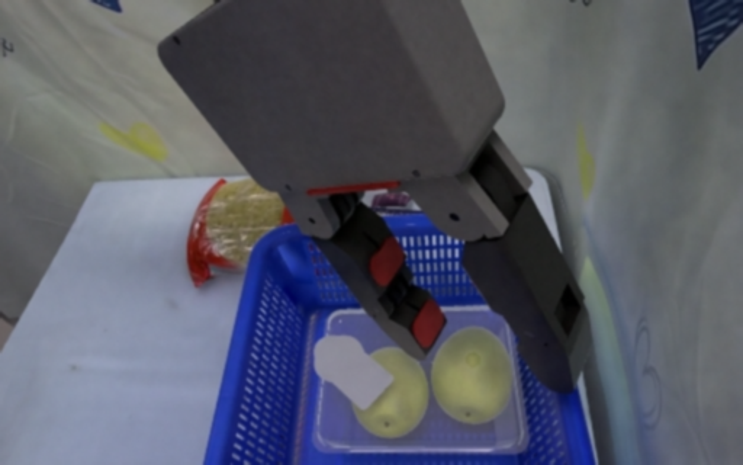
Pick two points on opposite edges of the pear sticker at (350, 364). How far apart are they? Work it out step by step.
Real span ≈ 3.6 cm
Endpoints: (333, 384), (364, 351)
Span in pixels = √((364 - 333)² + (384 - 351)²) = 45 px
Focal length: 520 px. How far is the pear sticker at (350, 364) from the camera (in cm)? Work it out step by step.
Depth = focal length · real span / span in pixels = 520 · 3.6 / 45 = 41.6 cm
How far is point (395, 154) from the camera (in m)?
0.25
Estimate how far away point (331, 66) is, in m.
0.23
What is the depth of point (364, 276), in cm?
37.3
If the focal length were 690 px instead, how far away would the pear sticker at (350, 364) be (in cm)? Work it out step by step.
Depth = focal length · real span / span in pixels = 690 · 3.6 / 45 = 55.2 cm
